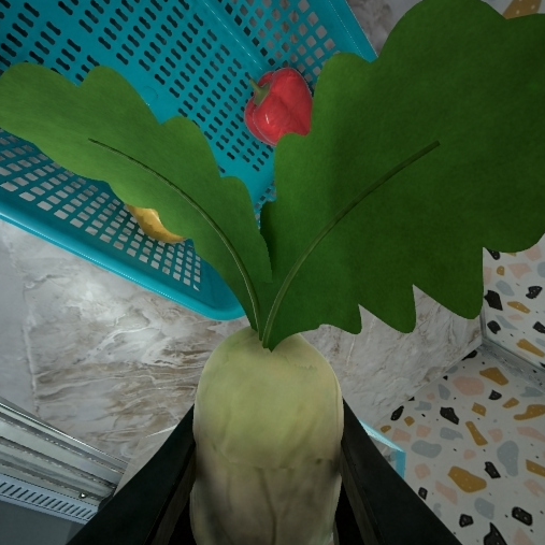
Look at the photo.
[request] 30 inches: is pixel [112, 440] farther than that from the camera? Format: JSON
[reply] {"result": false}
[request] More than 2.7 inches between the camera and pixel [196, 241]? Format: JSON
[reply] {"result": true}
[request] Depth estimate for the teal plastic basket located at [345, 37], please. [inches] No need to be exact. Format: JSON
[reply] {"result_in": 8}
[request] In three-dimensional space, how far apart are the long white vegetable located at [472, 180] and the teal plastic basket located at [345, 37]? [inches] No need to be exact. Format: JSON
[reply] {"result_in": 9}
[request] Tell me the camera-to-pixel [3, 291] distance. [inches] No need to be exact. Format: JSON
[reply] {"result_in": 11}
